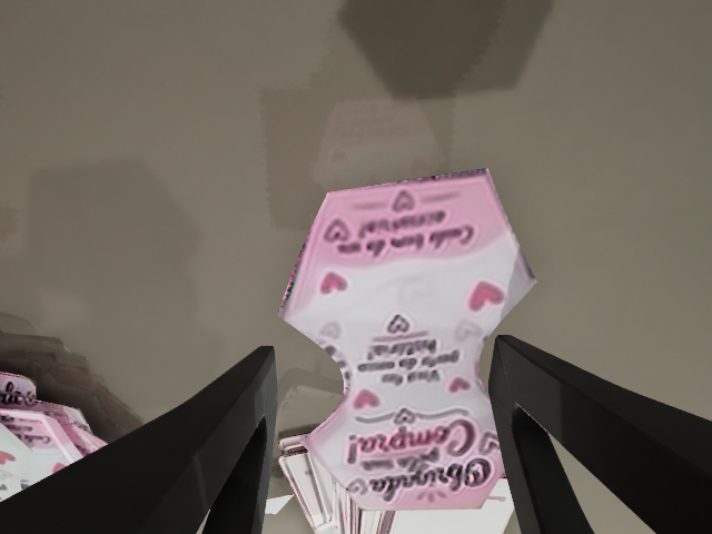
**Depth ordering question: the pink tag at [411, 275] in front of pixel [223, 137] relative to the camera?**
yes

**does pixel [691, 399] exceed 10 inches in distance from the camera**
no

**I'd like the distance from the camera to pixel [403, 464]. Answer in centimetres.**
11.7

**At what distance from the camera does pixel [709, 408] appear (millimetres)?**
176

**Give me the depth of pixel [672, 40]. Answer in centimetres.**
12.3

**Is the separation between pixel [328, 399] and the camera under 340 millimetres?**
yes

